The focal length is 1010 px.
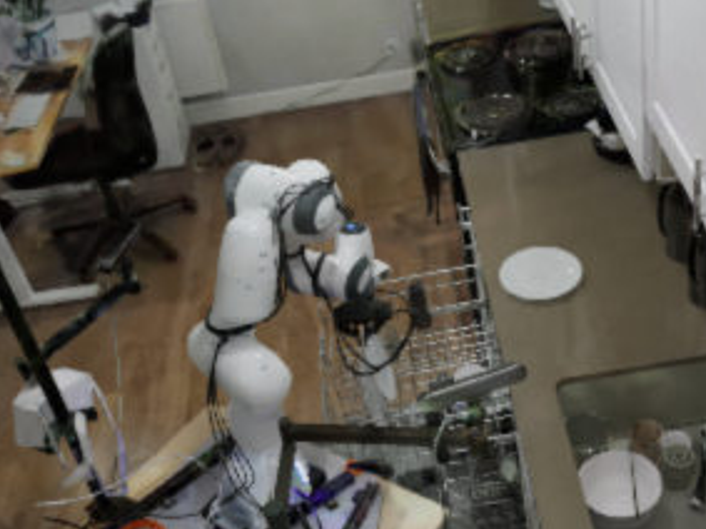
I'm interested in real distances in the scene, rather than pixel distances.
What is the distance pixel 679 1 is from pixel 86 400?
1420 mm

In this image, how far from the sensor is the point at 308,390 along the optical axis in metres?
3.62

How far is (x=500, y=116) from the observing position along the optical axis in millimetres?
3088

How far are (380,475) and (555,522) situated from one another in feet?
1.39

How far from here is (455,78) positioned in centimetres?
334.9

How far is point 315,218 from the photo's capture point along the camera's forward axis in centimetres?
183.2

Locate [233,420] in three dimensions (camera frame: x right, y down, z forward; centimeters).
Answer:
(-22.8, 29.9, 197.7)

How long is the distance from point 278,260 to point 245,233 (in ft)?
0.29

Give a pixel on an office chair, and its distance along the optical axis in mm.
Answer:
[118,150], 4064 mm

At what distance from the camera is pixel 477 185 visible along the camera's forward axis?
2820 millimetres

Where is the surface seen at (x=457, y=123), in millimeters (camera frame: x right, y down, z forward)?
(325, -436, 3101)

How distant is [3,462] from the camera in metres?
3.62

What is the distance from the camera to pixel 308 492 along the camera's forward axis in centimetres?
209.3

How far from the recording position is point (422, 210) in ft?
14.35

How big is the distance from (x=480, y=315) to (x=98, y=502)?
153.5 centimetres

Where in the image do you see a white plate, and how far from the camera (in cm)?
(557, 270), 245.3 cm

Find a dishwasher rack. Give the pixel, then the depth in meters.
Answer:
(432, 415), 2.386 meters
